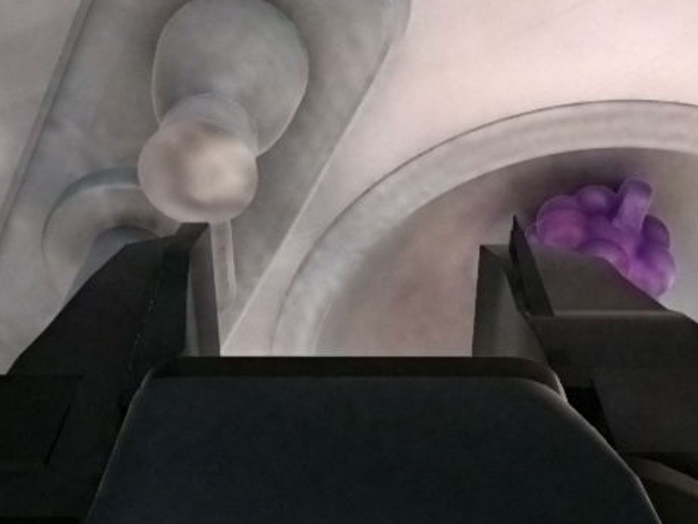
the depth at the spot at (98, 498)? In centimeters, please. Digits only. 4.7
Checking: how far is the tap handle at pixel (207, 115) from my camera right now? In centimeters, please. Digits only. 13.4
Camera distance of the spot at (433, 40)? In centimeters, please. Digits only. 18.8
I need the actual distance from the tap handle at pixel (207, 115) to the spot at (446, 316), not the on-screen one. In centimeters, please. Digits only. 17.1
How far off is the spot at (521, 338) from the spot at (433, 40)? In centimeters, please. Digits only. 9.9
